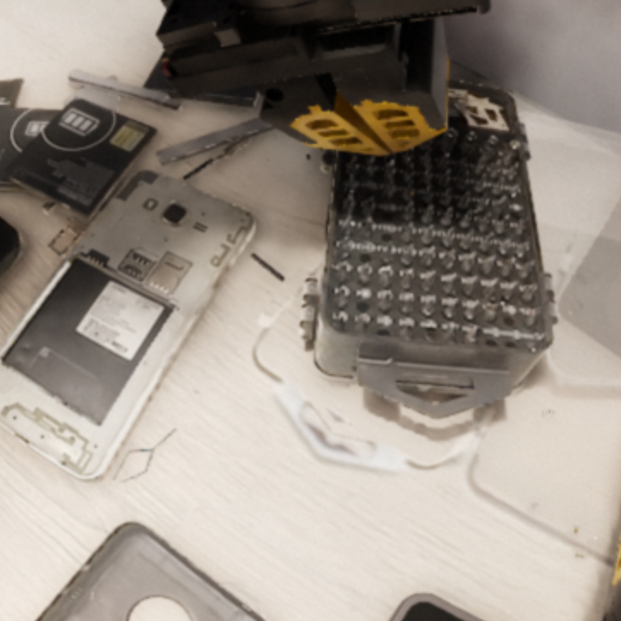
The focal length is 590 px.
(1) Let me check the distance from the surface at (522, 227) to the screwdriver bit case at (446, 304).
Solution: 2.1in.
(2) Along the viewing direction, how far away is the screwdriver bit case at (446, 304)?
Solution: 8.9in.
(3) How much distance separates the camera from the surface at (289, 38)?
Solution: 5.8in.
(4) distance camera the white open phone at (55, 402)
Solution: 9.1in.
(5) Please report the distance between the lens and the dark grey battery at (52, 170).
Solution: 11.4in.
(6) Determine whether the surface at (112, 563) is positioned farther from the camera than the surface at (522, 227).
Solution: No.
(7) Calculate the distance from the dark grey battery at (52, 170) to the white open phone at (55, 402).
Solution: 5.1in.
